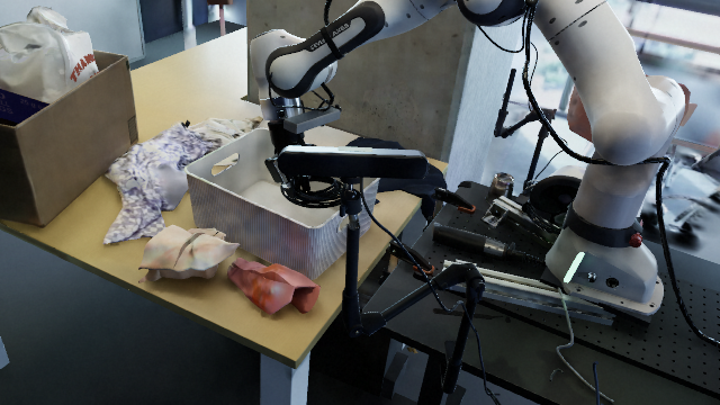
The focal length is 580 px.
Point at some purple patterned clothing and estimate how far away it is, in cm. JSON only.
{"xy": [144, 171], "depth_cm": 150.5}
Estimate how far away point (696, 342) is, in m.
1.078
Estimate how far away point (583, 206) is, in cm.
105.2
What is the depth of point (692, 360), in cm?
103.8
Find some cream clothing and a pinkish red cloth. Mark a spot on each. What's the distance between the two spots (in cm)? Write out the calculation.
Cream clothing: at (199, 244), depth ≈ 118.0 cm
Pinkish red cloth: at (262, 294), depth ≈ 117.2 cm
Offset across the image ≈ 16.4 cm
Depth offset = 118.0 − 117.2 = 0.8 cm
Total distance = √(offset across the image² + depth offset²) = √(16.4² + 0.8²) = 16.4 cm
